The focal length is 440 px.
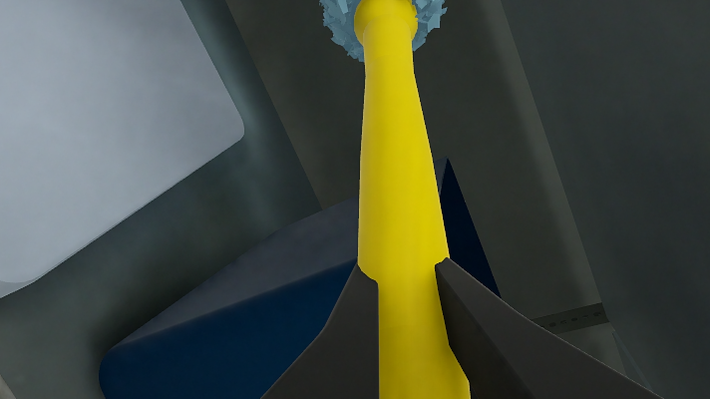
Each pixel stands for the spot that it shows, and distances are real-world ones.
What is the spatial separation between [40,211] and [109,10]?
0.746ft

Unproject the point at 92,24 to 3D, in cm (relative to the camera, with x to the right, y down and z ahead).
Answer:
(-23.0, -15.3, 38.4)

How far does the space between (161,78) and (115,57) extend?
0.188 ft

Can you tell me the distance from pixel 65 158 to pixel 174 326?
0.469 feet

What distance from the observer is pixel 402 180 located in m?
0.094

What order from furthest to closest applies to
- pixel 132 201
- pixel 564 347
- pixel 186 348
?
pixel 132 201 → pixel 186 348 → pixel 564 347

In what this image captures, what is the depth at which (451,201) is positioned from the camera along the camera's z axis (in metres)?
0.594

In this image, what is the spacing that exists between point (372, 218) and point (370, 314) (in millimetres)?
28

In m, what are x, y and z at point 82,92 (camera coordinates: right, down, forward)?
(-0.216, -0.085, 0.348)

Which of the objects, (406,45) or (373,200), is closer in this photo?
(373,200)

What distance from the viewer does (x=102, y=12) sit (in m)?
0.401

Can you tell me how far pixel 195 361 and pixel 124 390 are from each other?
0.069 m

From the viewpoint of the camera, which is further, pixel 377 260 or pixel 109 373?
pixel 109 373

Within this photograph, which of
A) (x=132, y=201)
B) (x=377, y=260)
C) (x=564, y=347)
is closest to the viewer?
(x=564, y=347)

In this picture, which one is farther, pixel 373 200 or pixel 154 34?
pixel 154 34

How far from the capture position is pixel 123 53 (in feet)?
1.343

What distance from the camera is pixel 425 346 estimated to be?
0.068 m

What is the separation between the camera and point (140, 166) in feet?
1.249

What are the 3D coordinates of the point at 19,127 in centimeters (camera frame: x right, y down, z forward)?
(-22.0, -4.7, 28.8)

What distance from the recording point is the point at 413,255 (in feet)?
0.262

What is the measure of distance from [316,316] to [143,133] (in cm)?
25.8

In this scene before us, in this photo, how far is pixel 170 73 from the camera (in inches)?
18.49

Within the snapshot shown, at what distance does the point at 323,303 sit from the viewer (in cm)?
24.9
